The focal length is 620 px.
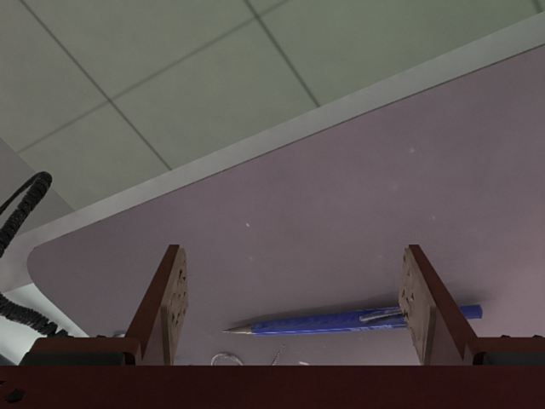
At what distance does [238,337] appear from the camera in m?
0.341

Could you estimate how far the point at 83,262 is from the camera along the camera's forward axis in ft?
1.099

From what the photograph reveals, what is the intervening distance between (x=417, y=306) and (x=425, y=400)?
68mm

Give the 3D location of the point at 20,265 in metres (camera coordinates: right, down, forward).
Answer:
(-0.167, 0.041, 0.410)

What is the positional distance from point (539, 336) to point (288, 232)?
135mm

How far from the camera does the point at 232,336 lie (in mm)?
343

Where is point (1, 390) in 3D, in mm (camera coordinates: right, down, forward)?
(-57, 39, 128)

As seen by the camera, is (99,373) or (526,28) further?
(526,28)

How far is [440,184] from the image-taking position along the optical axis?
23.0 cm

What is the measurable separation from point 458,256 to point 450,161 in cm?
4.9

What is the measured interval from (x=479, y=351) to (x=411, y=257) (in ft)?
0.209

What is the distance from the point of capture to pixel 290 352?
13.23 inches

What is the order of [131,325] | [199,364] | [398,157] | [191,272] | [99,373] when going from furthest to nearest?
[199,364], [191,272], [398,157], [131,325], [99,373]

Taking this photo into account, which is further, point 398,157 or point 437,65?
point 437,65

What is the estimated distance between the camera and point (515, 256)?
0.798 ft

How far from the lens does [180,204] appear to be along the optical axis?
0.918ft

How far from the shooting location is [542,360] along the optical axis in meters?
0.142
